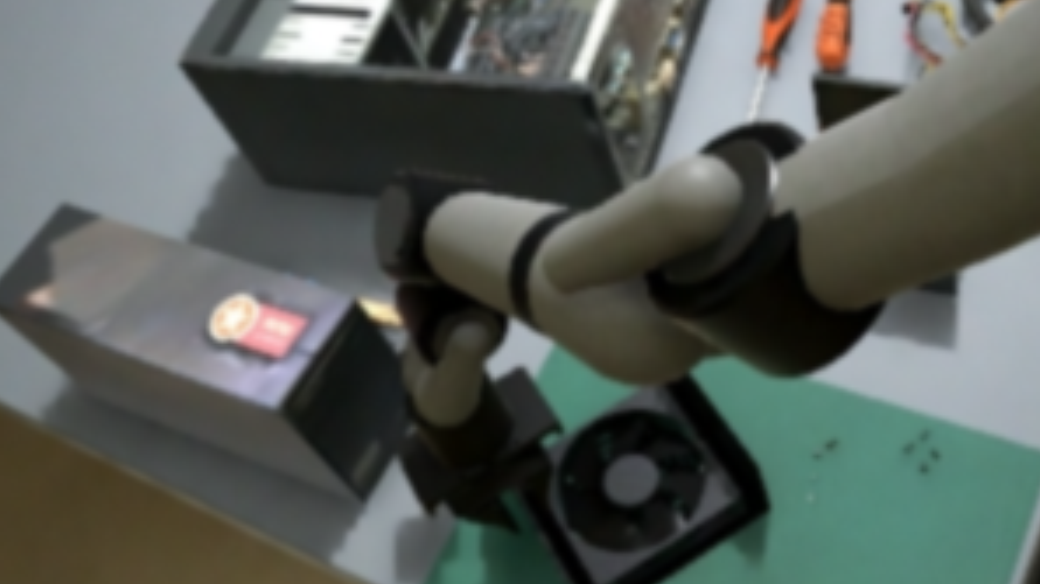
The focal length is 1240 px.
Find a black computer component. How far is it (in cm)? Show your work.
Pixel: (607, 550)
Edge pixels: (548, 552), (731, 430)
Apparent size = sqrt((731 - 548)^2 + (552 - 430)^2) = 220 px
Real size: about 16.4 cm
Depth = focal length * real size / apparent size = 1240 * 16.4 / 220 = 92.4 cm
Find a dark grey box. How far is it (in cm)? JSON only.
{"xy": [271, 347], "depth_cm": 87.9}
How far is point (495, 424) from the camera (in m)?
0.788
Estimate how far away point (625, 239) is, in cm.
48.4
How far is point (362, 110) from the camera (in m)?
1.041
